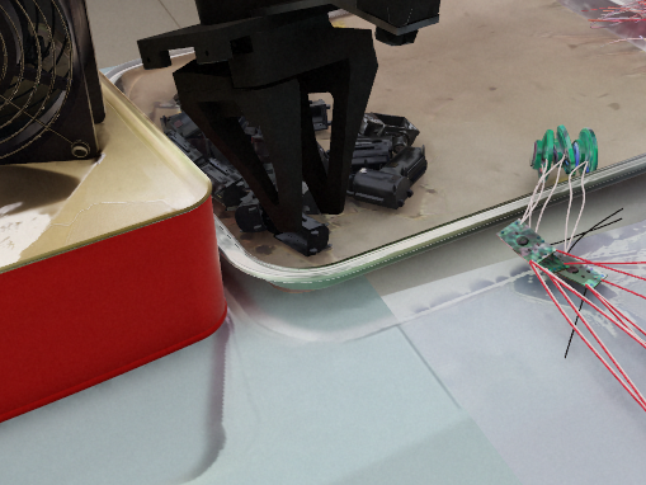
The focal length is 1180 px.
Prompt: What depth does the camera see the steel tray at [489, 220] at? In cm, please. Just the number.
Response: 56.6

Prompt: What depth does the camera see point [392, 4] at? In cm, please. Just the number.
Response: 46.3

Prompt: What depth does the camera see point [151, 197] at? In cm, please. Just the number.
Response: 51.8

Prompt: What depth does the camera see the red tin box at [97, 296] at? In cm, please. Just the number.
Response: 49.2

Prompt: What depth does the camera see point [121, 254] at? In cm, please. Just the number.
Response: 48.9

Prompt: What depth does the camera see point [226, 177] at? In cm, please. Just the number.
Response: 61.1

